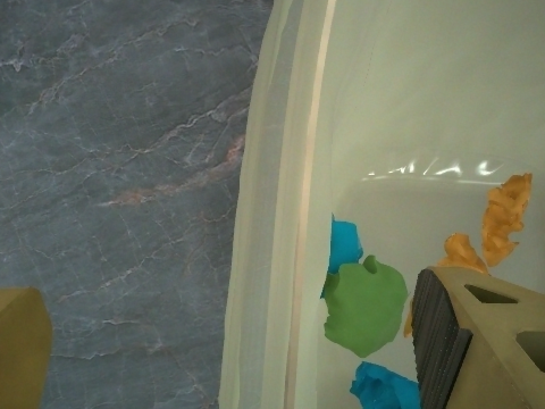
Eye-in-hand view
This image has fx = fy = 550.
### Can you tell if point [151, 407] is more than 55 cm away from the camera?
Nope

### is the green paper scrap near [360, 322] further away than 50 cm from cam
Nope

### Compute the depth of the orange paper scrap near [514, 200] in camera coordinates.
35.0 cm

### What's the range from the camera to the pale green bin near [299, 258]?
7.5 cm

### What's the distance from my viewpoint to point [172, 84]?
38.2 cm

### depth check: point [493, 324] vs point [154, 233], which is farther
Point [154, 233]

